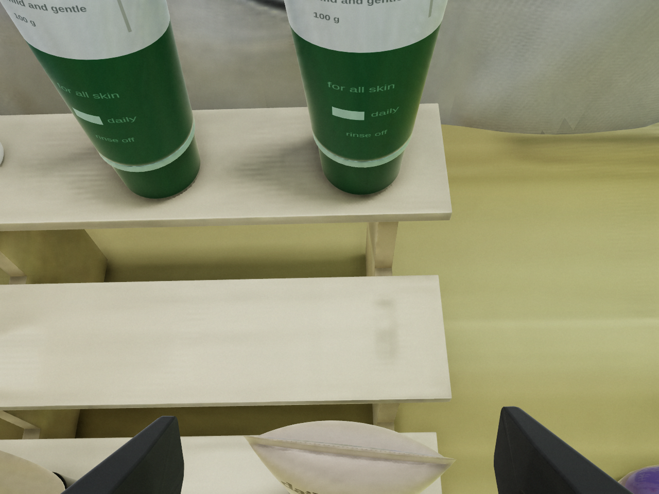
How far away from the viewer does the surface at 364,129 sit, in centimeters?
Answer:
about 17.4 centimeters
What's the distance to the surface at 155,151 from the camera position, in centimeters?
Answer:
about 18.5 centimeters
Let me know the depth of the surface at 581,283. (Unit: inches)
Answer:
about 12.6 inches
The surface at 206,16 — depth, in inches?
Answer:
about 10.8 inches
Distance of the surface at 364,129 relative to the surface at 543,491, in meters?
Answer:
about 0.114 meters
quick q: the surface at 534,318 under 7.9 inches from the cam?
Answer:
no
